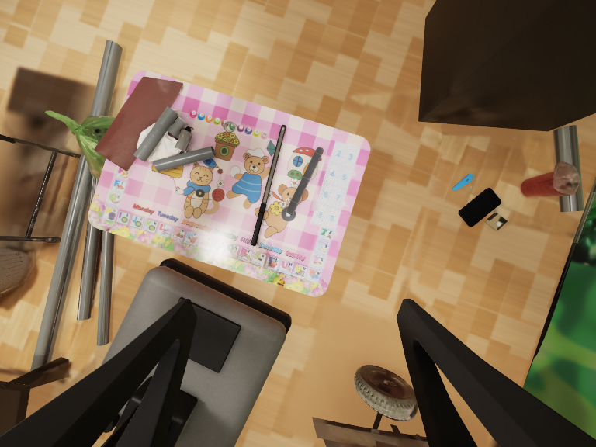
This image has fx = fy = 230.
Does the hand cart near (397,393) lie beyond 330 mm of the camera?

yes

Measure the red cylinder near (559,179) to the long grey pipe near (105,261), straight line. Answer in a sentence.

Measured in 3D, the distance from the red cylinder near (559,179) to the long grey pipe near (105,261) is 1515 mm.

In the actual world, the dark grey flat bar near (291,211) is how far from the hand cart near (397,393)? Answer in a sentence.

The 3D distance between the dark grey flat bar near (291,211) and the hand cart near (397,393) comes to 695 mm.

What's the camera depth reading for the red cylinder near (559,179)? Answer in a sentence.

The depth of the red cylinder near (559,179) is 709 mm.

